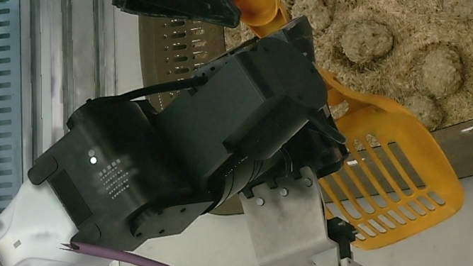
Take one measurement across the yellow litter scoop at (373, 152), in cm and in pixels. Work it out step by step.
Actual size ≈ 13.5 cm
Opposite edges: (332, 73), (416, 234)
Size in pixels = √((416 - 332)² + (234 - 73)²) = 182 px
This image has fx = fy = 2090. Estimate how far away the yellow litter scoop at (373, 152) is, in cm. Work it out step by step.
Distance = focal length · actual size / size in pixels = 2090 · 13.5 / 182 = 155.0 cm
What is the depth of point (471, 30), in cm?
170.7
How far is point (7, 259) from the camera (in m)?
1.268
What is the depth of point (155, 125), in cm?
129.6
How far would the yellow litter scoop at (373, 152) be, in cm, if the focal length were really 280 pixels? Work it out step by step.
Distance = focal length · actual size / size in pixels = 280 · 13.5 / 182 = 20.8 cm
